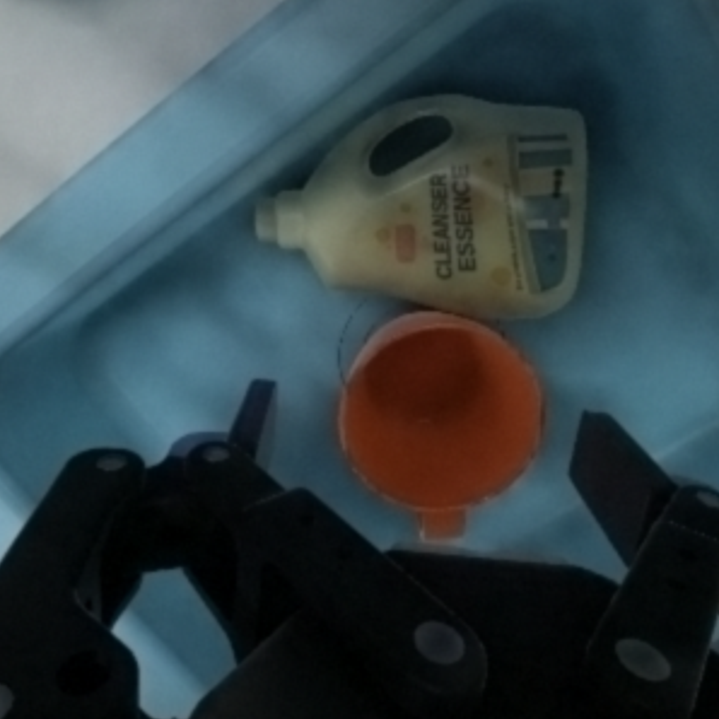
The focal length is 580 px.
(1) Give me the width of the orange container at (x=440, y=399), please.
Solution: Around 5.9 cm across.
(2) How far from the camera would you say the orange container at (x=440, y=399) is?
Solution: Approximately 20.2 cm.
